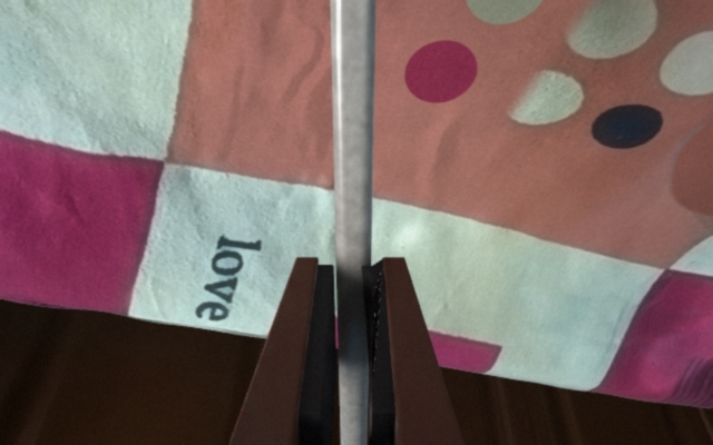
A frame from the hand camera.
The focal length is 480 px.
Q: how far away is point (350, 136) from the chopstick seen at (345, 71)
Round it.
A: 1 centimeter
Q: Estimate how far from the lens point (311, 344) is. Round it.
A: 7 centimeters
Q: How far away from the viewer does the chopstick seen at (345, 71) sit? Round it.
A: 7 centimeters
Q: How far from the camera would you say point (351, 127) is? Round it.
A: 8 centimeters
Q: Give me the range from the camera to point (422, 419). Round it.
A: 6 centimeters
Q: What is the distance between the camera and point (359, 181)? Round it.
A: 8 centimeters
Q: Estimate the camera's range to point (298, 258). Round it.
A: 9 centimeters
